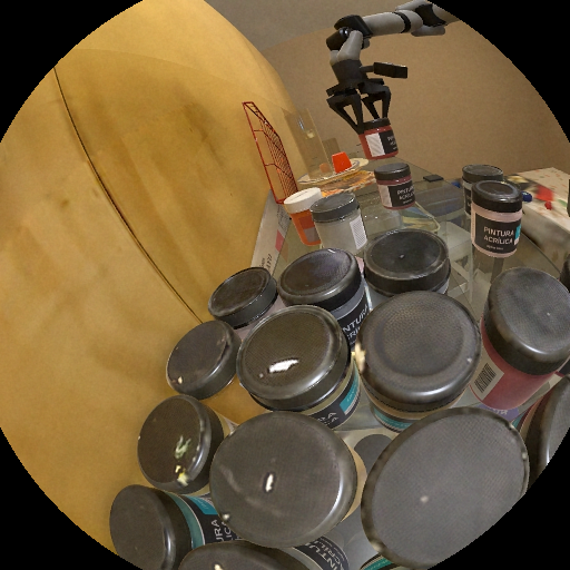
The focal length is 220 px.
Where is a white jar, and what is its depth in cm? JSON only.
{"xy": [345, 228], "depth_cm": 26.8}
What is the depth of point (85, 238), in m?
0.110
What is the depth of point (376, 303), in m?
0.157
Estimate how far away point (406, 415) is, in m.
0.081
